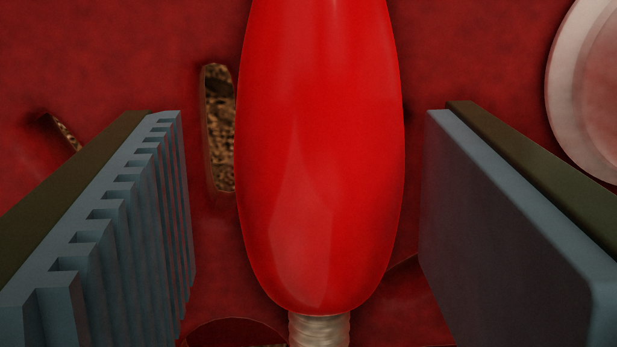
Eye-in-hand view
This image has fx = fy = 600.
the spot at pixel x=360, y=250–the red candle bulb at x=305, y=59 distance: 27 mm.
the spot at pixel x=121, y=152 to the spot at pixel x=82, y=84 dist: 36 mm.
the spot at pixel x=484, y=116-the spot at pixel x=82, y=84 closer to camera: The spot at pixel x=484, y=116.
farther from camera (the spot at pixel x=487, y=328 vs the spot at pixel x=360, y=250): The spot at pixel x=360, y=250.
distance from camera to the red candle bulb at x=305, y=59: 68 mm.
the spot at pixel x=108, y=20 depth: 88 mm.
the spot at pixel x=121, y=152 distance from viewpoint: 61 mm.
